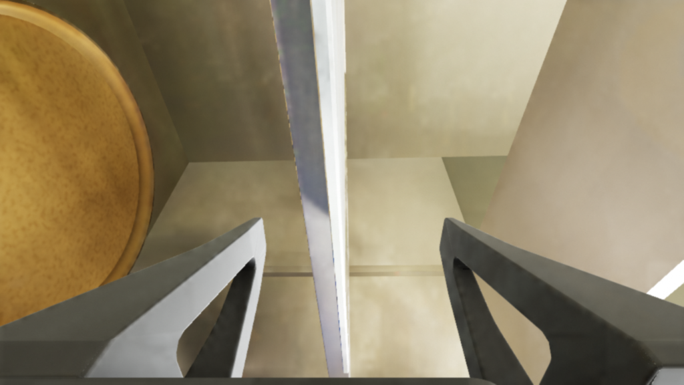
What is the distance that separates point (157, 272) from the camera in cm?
6.9

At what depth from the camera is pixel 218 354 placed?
0.308 ft

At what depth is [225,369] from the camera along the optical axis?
91 mm

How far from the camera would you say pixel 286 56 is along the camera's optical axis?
23.9cm

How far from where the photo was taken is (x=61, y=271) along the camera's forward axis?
63.6cm

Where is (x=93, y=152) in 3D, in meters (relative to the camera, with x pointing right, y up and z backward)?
(-0.522, 0.085, -0.719)

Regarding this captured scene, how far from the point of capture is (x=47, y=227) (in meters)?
0.608

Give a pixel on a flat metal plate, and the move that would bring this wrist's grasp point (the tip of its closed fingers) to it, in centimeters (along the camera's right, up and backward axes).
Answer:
(332,39), offset (-0.6, 5.1, 4.1)

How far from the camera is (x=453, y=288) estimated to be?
0.360 feet

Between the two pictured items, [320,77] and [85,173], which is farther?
[85,173]

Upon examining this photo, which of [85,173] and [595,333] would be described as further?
[85,173]

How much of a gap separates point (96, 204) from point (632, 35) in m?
0.986

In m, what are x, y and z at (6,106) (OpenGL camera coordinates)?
(-0.527, 0.135, -0.539)

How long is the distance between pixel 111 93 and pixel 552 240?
0.994 meters

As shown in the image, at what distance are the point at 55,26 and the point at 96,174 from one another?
0.283 metres

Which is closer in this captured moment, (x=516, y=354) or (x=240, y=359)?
(x=240, y=359)

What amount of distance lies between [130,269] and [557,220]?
924mm

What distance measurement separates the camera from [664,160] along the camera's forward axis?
431mm
